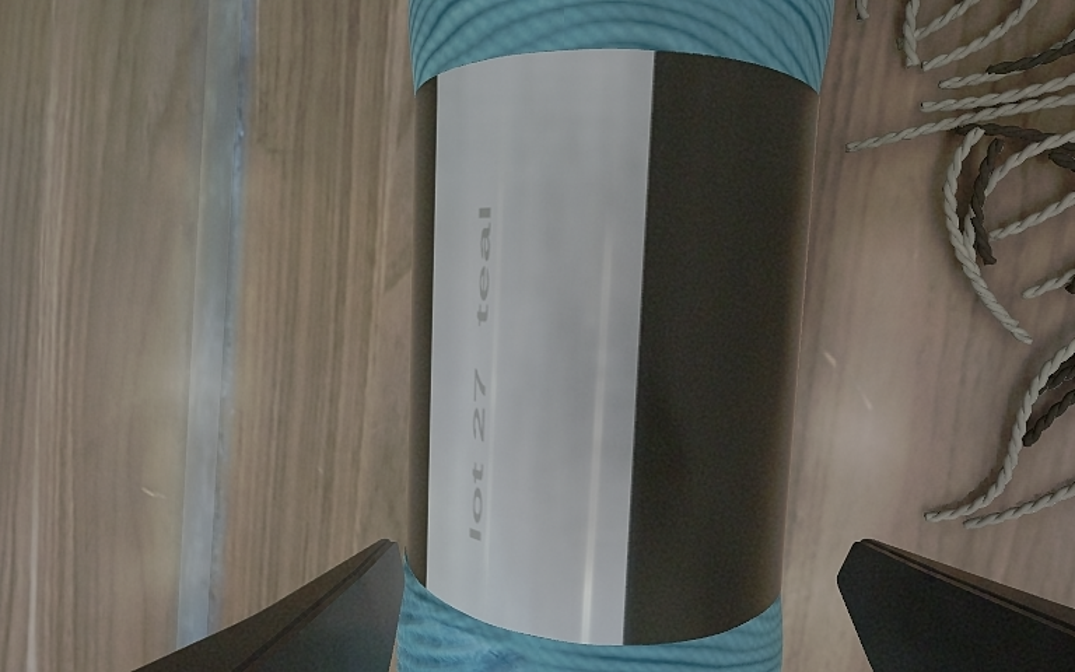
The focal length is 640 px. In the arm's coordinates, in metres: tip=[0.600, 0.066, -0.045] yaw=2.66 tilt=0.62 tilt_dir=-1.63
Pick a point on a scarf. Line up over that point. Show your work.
Scarf: at (969, 122)
Spot straight below the gripper: (643, 503)
Offset right in the picture: about 0.083 m
Offset up in the picture: about 0.092 m
Picture right, in the arm's axes = (cos(yaw), sin(yaw)) = (cos(2.66), sin(2.66)) = (-0.886, 0.463)
Picture up, in the arm's axes = (-sin(yaw), cos(yaw)) = (-0.463, -0.886)
Move = offset right * picture right + offset up * picture up = 0.083 * (-0.886, 0.463) + 0.092 * (-0.463, -0.886) = (-0.116, -0.043) m
Goal = tip + move = (0.600, 0.066) + (-0.116, -0.043) = (0.484, 0.023) m
Length of the move = sqrt((-0.116)^2 + (-0.043)^2) = 0.124 m
Lined up already (within 0.02 m)? 0.124 >= 0.02, so no
